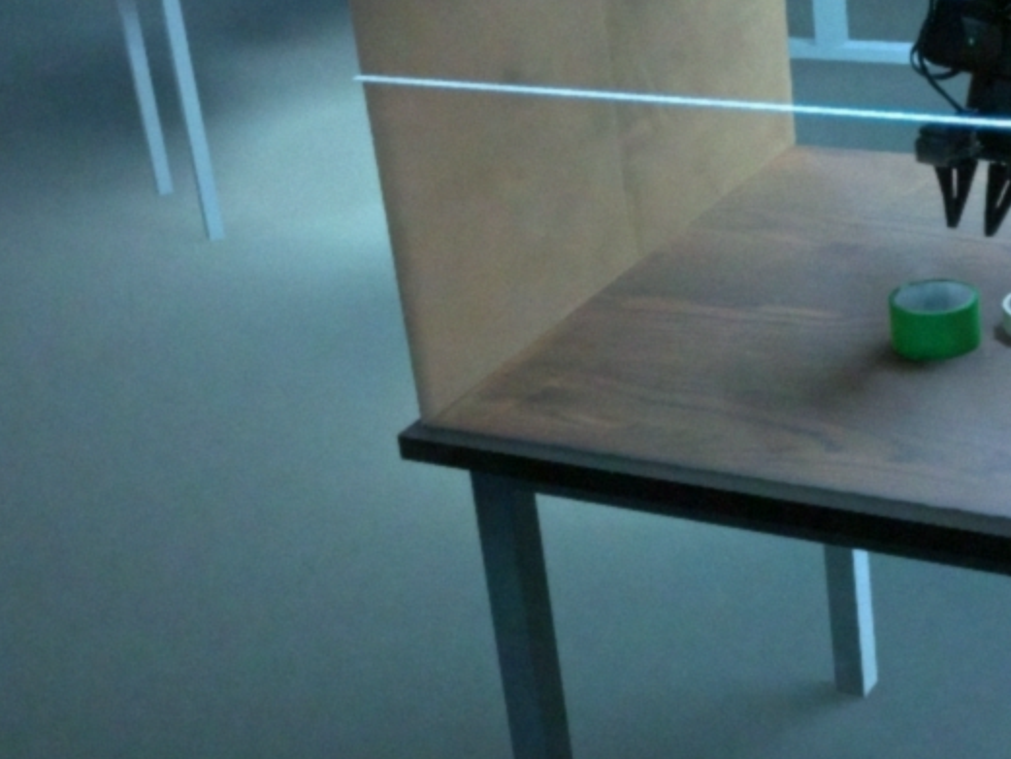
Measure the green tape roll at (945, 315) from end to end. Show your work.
Physical size ≈ 8.7 cm
Opposite edges: (891, 322), (979, 317)
Size in the image = √((979 - 891)² + (322 - 317)²) = 88 px
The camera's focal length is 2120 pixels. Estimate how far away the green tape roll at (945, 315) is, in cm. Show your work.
Depth = focal length × physical size / size in the image = 2120 × 8.7 / 88 = 209.6 cm
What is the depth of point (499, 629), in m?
2.119
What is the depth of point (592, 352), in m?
2.168
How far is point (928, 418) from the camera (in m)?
1.963
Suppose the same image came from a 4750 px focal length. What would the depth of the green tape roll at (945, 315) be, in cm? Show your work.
Depth = focal length × physical size / size in the image = 4750 × 8.7 / 88 = 469.6 cm
